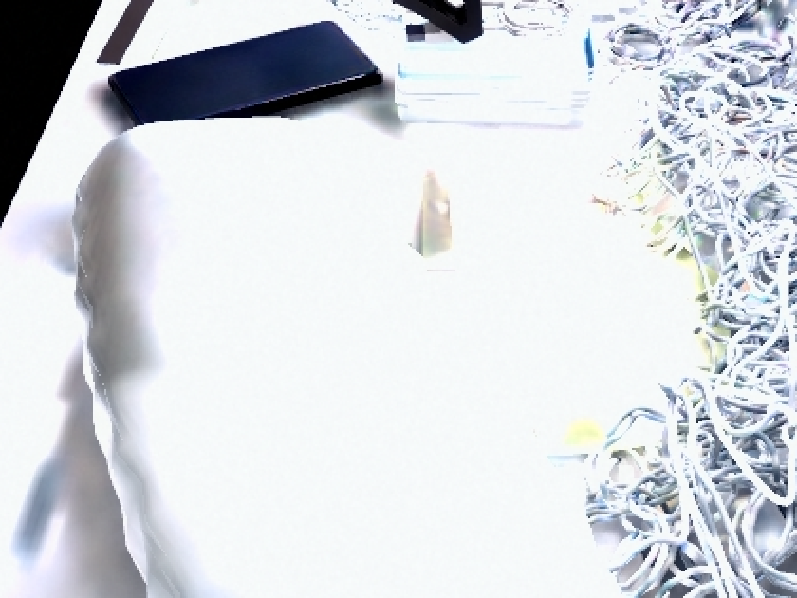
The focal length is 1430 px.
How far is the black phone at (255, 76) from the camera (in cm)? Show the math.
Actual span ~ 16.3 cm
Edge pixels: (125, 109), (362, 50)
Span in the image = sqrt((362 - 125)**2 + (109 - 50)**2) = 244 px
Depth = focal length * actual span / span in the image = 1430 * 16.3 / 244 = 95.5 cm
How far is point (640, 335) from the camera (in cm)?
77.1
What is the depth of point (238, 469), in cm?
60.9
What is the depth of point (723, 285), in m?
0.785
